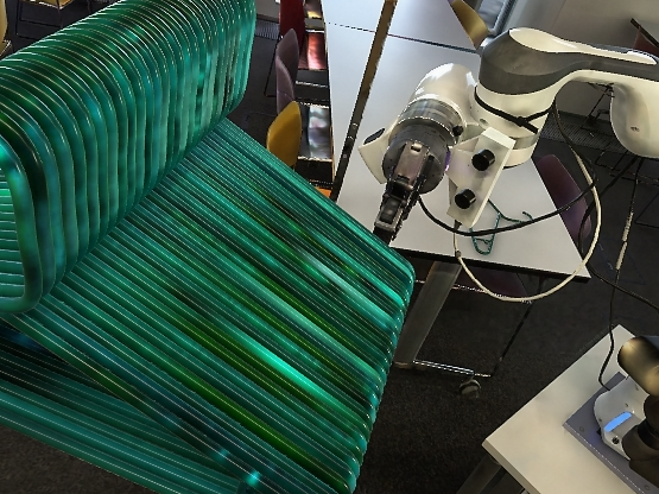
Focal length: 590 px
depth reading for the teal hanger at x=260, y=147:
48.6 cm
point x=504, y=213 camera depth:
187.3 cm
point x=457, y=103-point x=162, y=234 closer to camera:
point x=162, y=234
range point x=568, y=439 to the teal hanger at x=260, y=147:
107.0 cm
depth reading for point x=568, y=439:
125.7 cm
camera-nearest of point x=373, y=181 and point x=235, y=432:
point x=235, y=432
